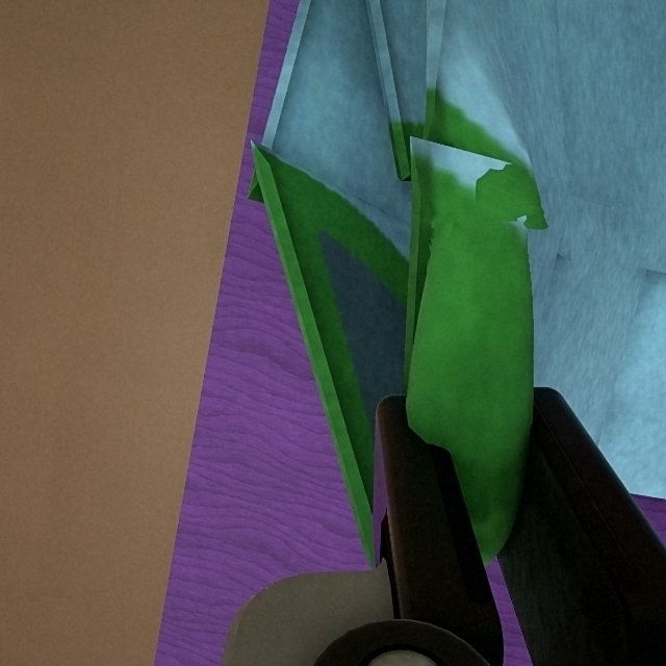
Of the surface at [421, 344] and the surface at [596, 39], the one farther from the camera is the surface at [596, 39].
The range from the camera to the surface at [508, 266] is 6.8 cm.
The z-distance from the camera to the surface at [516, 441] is 6.5 cm.
